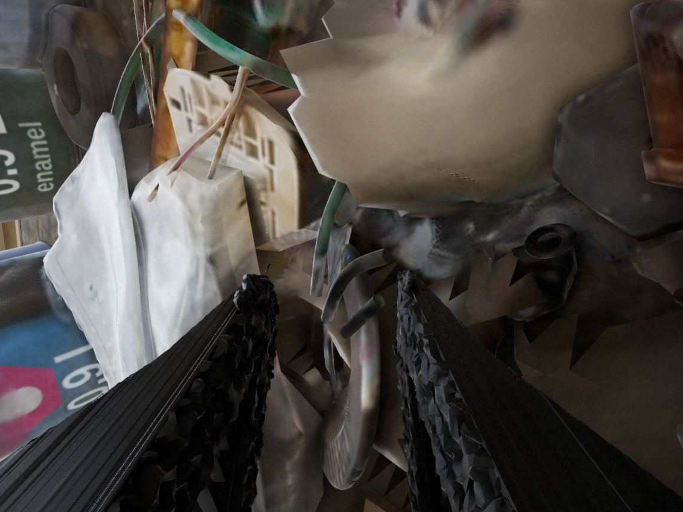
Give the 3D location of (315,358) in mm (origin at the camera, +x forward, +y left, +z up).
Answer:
(177, 11, -42)

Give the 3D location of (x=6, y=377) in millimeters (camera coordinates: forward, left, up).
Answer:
(225, 169, -62)

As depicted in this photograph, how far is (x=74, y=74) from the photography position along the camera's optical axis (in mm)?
247

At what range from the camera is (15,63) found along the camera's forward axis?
242mm

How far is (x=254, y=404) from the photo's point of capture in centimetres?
8.0

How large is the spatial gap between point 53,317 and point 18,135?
0.116 meters

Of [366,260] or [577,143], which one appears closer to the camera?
[577,143]

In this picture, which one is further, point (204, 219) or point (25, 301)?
point (25, 301)

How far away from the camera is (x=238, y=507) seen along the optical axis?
7.2 cm

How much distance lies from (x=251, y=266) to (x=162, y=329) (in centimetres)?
3.7

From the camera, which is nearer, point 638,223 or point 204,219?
point 638,223

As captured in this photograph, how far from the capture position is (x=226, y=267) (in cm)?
13.7

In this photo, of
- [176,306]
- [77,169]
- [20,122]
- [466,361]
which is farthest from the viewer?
[20,122]

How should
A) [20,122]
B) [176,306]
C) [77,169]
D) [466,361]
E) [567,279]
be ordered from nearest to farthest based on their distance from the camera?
1. [466,361]
2. [567,279]
3. [176,306]
4. [77,169]
5. [20,122]

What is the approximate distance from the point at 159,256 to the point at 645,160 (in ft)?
0.493

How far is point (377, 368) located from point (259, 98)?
0.297 feet

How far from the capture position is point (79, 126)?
0.240 metres

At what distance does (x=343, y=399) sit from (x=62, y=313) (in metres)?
0.186

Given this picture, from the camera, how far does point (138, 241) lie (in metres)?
0.181

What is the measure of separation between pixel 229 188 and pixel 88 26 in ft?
0.487

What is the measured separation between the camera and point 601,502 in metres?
0.037

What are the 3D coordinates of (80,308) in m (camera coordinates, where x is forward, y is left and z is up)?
(0.242, 0.143, -0.029)

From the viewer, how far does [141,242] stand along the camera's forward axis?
0.179 metres
